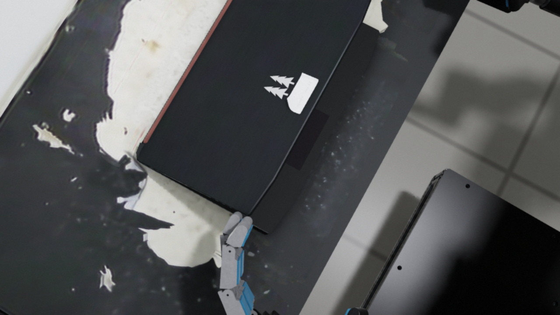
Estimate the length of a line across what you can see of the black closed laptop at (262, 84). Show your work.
True span ≈ 26.5 cm
Edges: (197, 49), (335, 125)
Span in the image = √((335 − 197)² + (125 − 49)²) = 158 px
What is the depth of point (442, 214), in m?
1.343
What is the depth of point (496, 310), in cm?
130.2
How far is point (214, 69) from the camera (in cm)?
96.9
